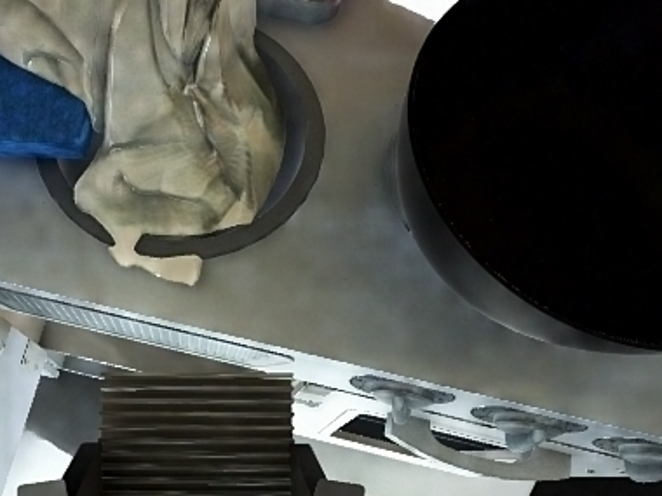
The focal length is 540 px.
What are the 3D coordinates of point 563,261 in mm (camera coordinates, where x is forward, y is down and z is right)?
(293, 10, 105)

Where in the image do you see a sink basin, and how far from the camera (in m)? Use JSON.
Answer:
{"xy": [303, 169], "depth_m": 0.313}

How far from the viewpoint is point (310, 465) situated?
0.137 meters

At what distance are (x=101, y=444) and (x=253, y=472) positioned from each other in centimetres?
4.5

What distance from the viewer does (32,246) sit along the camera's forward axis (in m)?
0.259

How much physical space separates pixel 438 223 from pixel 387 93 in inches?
6.16

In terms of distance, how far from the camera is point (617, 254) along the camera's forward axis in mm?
301

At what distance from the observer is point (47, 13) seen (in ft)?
0.820

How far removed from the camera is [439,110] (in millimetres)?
297

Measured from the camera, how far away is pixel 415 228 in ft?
0.785

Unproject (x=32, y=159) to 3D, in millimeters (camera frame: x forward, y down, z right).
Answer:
(278, -49, -165)

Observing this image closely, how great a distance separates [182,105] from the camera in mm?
294

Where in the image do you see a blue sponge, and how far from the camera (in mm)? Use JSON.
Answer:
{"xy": [23, 96], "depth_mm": 267}

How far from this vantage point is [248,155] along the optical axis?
1.008 feet

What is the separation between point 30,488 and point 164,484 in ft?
0.187
